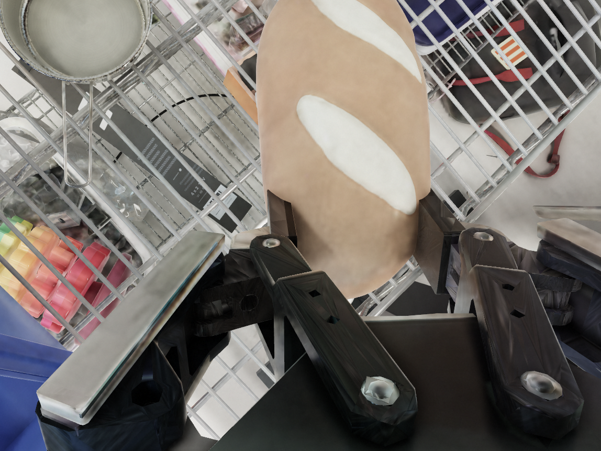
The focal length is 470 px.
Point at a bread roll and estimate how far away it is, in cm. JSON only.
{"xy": [333, 133], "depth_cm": 14.8}
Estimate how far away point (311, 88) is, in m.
0.155
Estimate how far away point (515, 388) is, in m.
0.073
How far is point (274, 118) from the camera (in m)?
0.165
